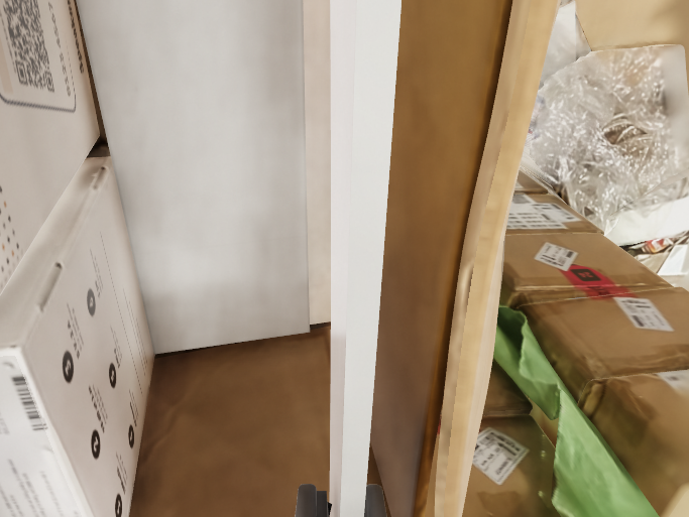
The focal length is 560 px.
Estimate the camera's range to the spot at (636, 224).
about 1216 mm
What's the distance from my viewpoint to the spot at (307, 418)?
about 302 mm
Determine whether the spot at (225, 258) is located at a distance greater than 200 mm from the camera. True or false?
true
What is the depth value of the spot at (106, 83)?
about 252 mm
Order the spot at (424, 294) and the spot at (472, 188) by distance to the camera: which is closest?
the spot at (472, 188)
